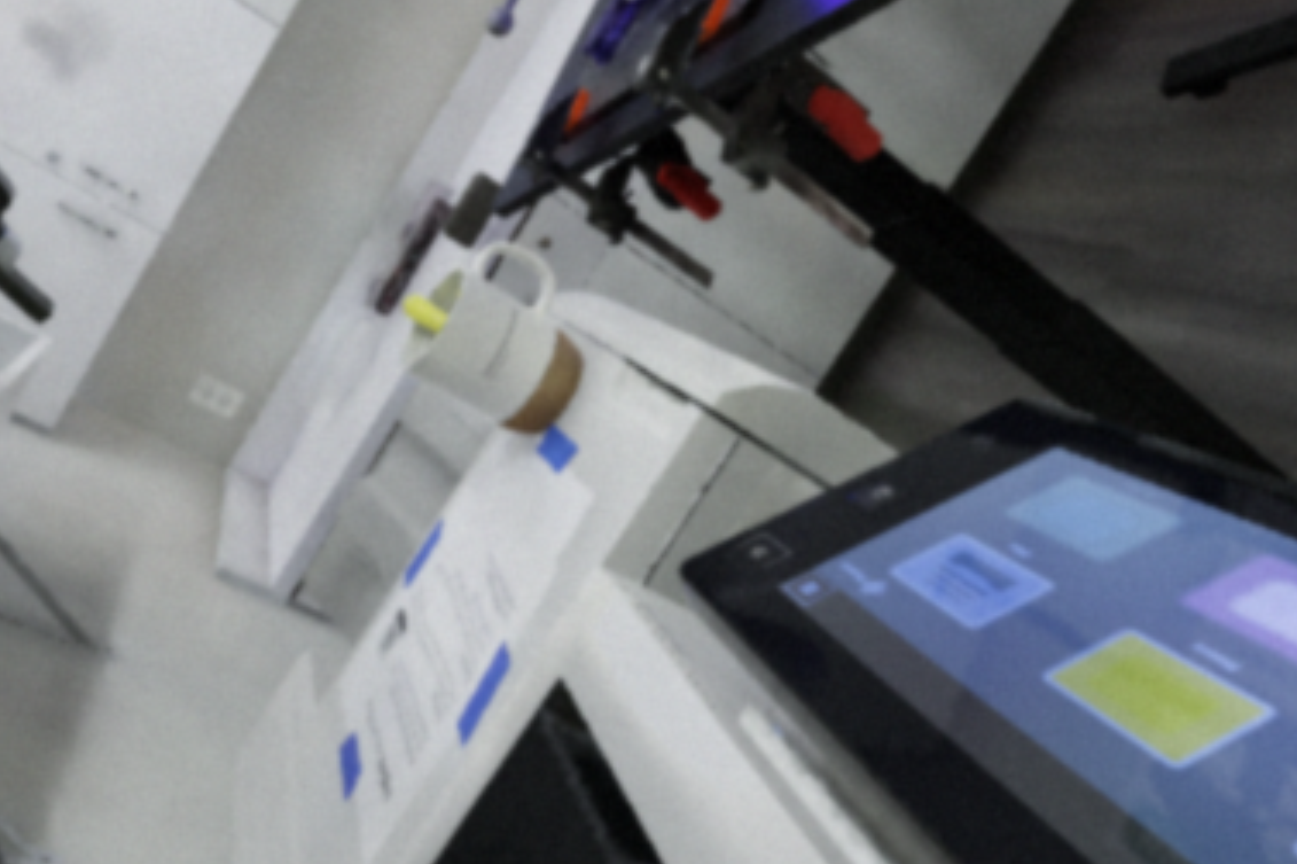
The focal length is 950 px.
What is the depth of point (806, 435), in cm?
56.2
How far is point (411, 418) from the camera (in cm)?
101.8
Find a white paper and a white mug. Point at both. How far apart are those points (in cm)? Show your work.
White paper: at (524, 500), depth ≈ 67.8 cm
White mug: at (493, 363), depth ≈ 66.7 cm
Difference across the image ≈ 10.1 cm
Depth difference = 67.8 - 66.7 = 1.1 cm
Total distance = √(difference across the image² + depth difference²) = √(10.1² + 1.1²) = 10.2 cm
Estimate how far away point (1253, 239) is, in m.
1.407
